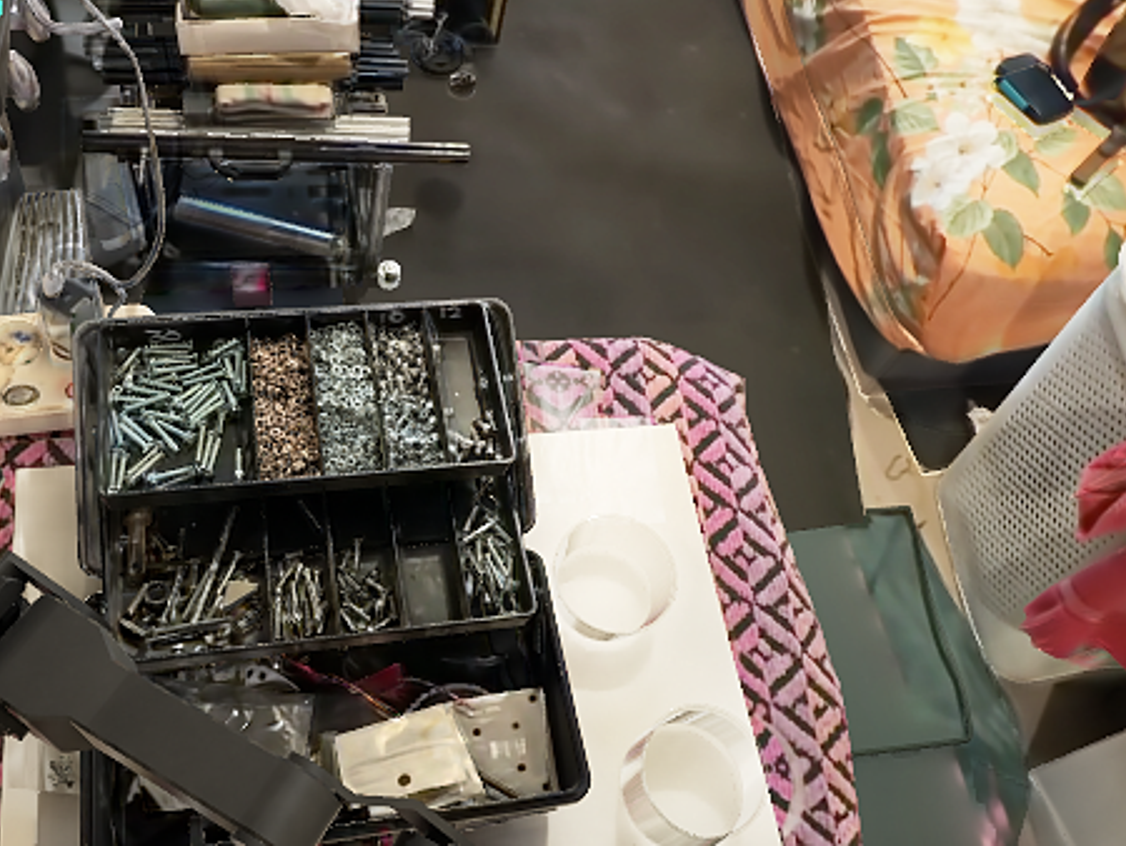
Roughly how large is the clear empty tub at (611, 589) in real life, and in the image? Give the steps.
Physical size ≈ 9.9 cm
Edges: (615, 513), (615, 640)
Apparent size = 640 - 513 = 127 px
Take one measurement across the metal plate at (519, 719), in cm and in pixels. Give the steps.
Physical size ≈ 6.0 cm
Edges: (492, 696), (506, 785)
Apparent size = √((506 - 492)² + (785 - 696)²) = 90 px
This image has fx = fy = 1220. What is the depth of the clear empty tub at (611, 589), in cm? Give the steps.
Depth = focal length · physical size / apparent size = 1220 · 9.9 / 127 = 95.1 cm
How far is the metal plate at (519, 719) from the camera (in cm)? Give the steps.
Depth = focal length · physical size / apparent size = 1220 · 6.0 / 90 = 81.3 cm
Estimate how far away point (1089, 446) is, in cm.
152.3
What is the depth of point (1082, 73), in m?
1.949
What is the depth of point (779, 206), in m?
2.173
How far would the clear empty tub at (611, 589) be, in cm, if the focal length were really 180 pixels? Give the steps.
Depth = focal length · physical size / apparent size = 180 · 9.9 / 127 = 14.0 cm
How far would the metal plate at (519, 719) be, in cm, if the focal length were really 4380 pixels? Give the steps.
Depth = focal length · physical size / apparent size = 4380 · 6.0 / 90 = 292.0 cm
